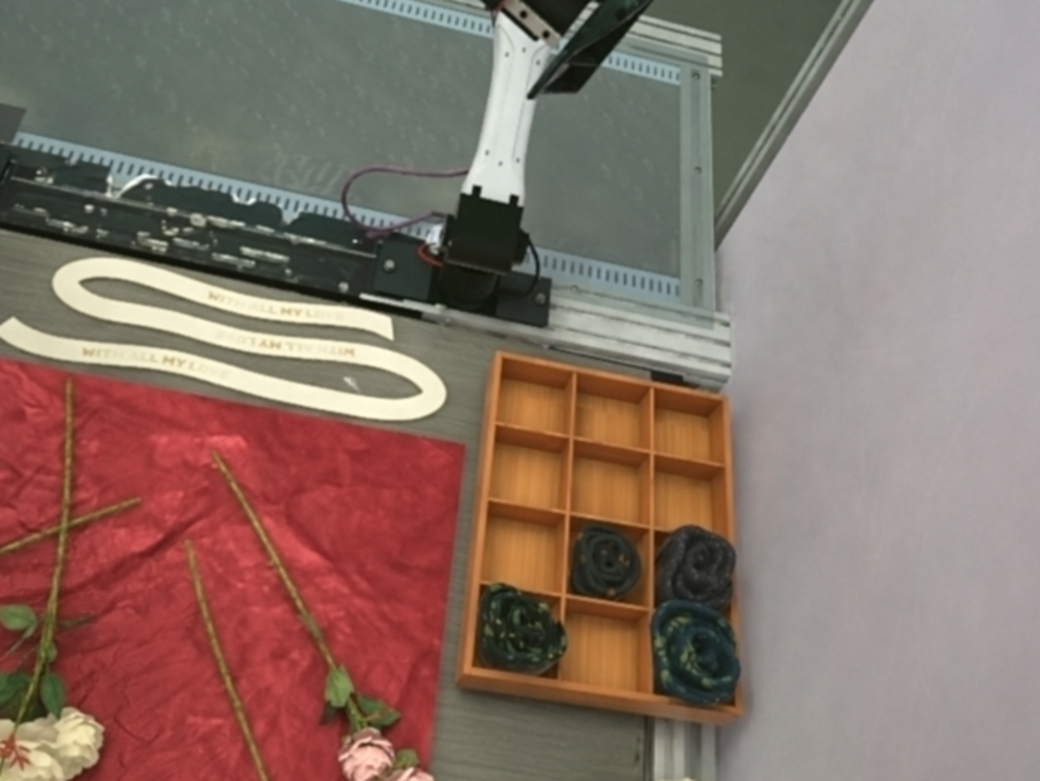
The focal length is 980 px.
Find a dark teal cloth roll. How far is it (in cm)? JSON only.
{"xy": [703, 647], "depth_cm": 90.6}
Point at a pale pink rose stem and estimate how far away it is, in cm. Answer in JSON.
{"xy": [364, 771], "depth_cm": 80.7}
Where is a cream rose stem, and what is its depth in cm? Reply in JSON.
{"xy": [5, 754], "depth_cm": 71.2}
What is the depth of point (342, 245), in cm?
111.1
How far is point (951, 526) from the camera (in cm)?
66.8
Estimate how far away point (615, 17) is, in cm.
61.4
